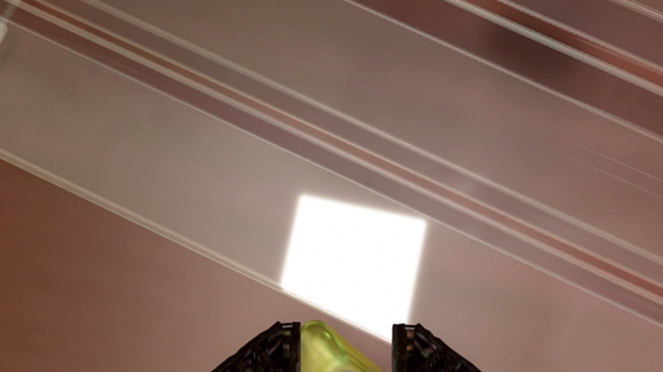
Between the spot at (110, 223) and the spot at (291, 328), the lens is nearest to the spot at (291, 328).
From where the picture was taken, the spot at (332, 331) is about 16.3 centimetres away.
The estimated depth of the spot at (153, 250) from the camera is 24.1 centimetres.
The range from the camera to the spot at (549, 240) is 24.1 centimetres.
From where the picture was taken, the spot at (203, 286) is about 23.9 centimetres away.
The real-world distance between the spot at (291, 328) and the spot at (110, 223) is approximately 12.6 centimetres.
The distance separating the spot at (203, 286) and the spot at (549, 240) is roughly 10.6 centimetres.
Straight-line distance, the spot at (332, 331) to the spot at (88, 334): 10.4 centimetres.
